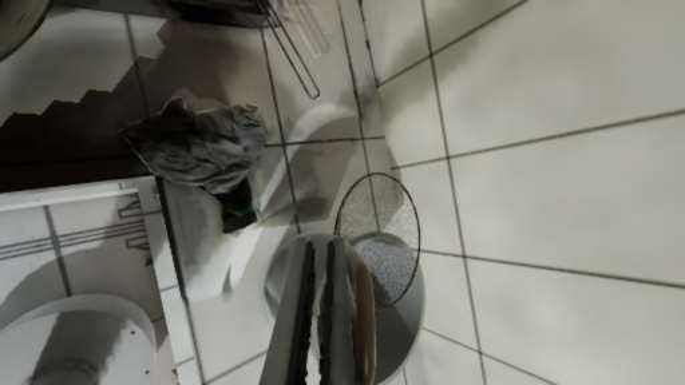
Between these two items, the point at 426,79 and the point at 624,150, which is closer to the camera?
the point at 624,150

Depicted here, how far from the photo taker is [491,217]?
751mm

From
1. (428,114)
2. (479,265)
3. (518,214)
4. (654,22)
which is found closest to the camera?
(654,22)

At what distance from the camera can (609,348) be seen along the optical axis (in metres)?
0.591

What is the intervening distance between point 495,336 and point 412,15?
1.024 metres

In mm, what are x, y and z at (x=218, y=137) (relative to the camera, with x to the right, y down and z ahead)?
(-294, -132, 633)

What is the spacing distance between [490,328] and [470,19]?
2.914ft

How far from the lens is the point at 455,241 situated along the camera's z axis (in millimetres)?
857

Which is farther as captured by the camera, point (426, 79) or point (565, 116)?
point (426, 79)

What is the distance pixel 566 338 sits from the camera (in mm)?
655

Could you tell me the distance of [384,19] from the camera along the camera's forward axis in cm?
93.3

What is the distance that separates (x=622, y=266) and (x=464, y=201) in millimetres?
355

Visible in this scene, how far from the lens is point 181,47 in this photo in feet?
2.138

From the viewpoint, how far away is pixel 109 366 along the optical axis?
92.1 centimetres

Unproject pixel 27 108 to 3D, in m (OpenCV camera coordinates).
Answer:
(-0.591, -0.157, 0.499)

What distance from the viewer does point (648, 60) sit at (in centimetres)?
47.8

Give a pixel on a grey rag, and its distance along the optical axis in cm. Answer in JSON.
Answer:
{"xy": [210, 155], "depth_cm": 62.7}

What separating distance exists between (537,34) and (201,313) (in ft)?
3.319
